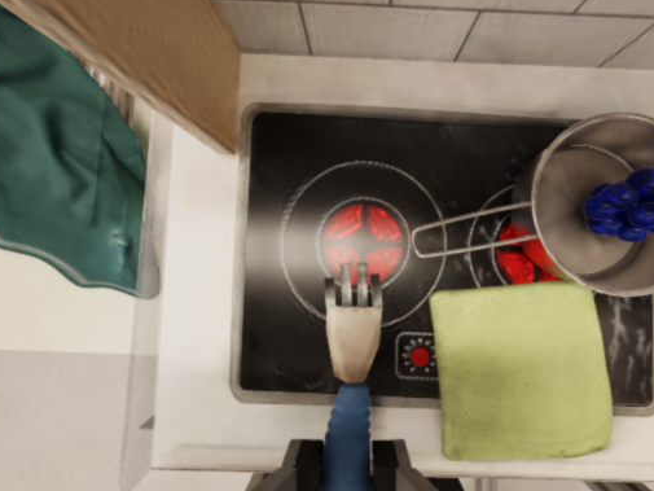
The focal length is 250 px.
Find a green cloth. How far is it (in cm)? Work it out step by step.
Pixel: (491, 372)
Opposite edges: (515, 283), (529, 459)
Size in the image = √((529 - 515)² + (459 - 283)²) = 177 px
True size ≈ 11.1 cm
Depth = focal length · true size / size in the image = 250 · 11.1 / 177 = 15.7 cm
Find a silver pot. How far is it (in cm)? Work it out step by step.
Pixel: (639, 272)
Opposite edges: (554, 275), (585, 119)
Size in the image = √((585 - 554)² + (275 - 119)²) = 159 px
True size ≈ 8.9 cm
Depth = focal length · true size / size in the image = 250 · 8.9 / 159 = 14.0 cm
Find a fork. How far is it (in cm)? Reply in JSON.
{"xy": [347, 345], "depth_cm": 11.0}
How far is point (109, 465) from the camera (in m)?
0.675
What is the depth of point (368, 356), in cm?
11.0
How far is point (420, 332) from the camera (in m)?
0.162
